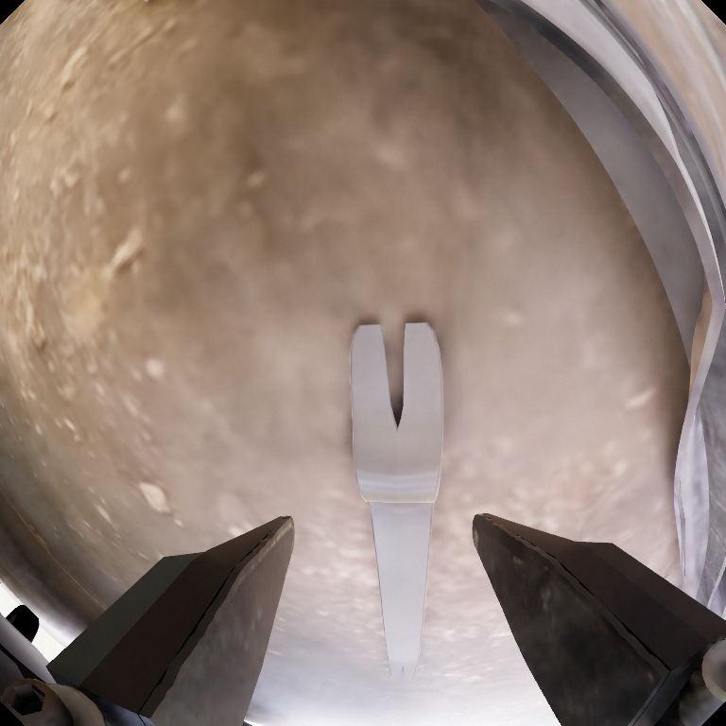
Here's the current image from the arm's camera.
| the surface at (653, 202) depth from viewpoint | 1.7 inches |
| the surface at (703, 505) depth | 3.3 inches |
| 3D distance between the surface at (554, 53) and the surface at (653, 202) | 1.3 inches |
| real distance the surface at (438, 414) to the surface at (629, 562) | 2.5 inches |
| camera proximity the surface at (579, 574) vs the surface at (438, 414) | the surface at (579, 574) |
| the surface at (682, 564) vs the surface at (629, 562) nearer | the surface at (629, 562) |
